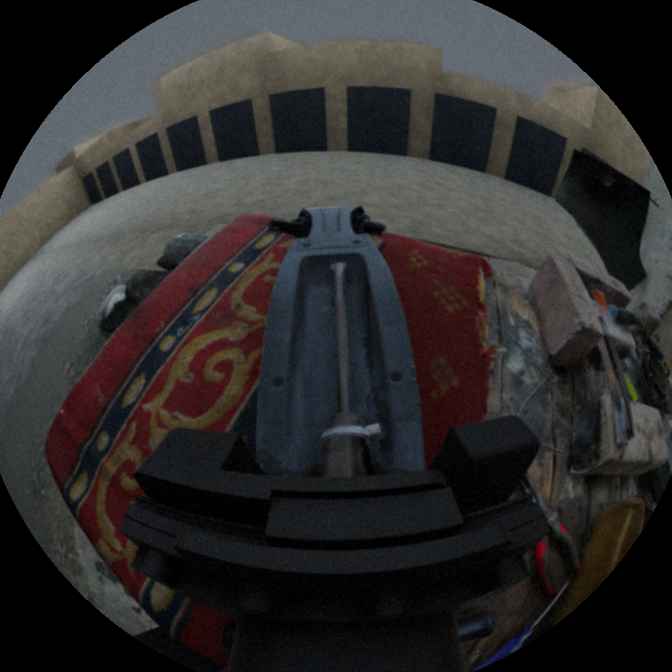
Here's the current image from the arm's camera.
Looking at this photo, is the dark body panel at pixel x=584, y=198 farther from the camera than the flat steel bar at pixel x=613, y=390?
yes
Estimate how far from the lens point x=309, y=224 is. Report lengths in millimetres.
about 427 mm
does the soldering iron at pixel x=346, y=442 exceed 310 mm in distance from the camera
no
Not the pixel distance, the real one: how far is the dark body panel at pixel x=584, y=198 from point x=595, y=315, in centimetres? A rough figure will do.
about 45 cm
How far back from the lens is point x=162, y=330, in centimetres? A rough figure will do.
about 36 cm
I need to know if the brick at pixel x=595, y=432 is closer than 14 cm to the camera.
no
